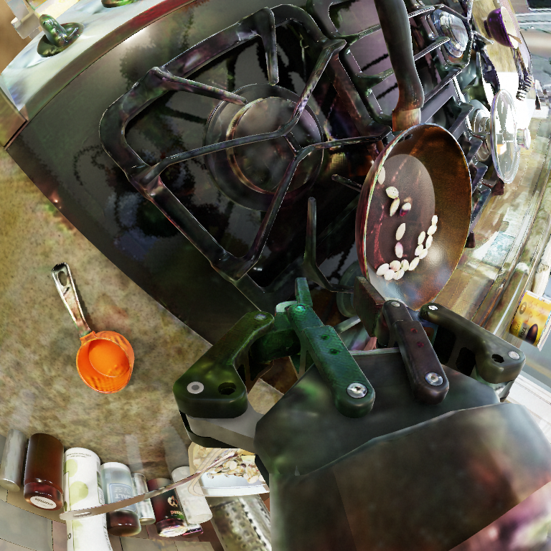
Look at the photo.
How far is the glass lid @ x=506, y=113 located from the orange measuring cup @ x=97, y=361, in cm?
69.7
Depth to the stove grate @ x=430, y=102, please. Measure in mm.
293
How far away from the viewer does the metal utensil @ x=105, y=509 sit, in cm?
16.2
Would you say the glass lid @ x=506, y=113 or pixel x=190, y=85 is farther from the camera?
glass lid @ x=506, y=113
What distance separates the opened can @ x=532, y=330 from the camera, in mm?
311
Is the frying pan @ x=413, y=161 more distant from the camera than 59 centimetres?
no
